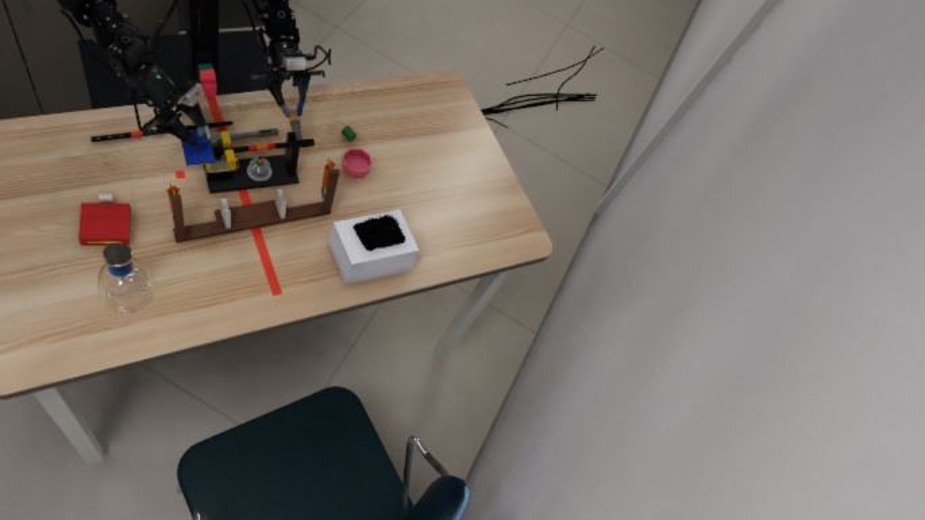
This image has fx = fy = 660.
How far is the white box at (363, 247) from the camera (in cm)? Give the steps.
True span ≈ 17.2 cm
Edges: (333, 254), (413, 237)
Span in the image = √((413 - 333)² + (254 - 237)²) = 82 px
Depth = focal length × true span / span in the image = 660 × 17.2 / 82 = 138.4 cm
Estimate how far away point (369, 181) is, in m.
1.54
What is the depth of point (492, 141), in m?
1.70
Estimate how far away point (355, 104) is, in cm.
163.7
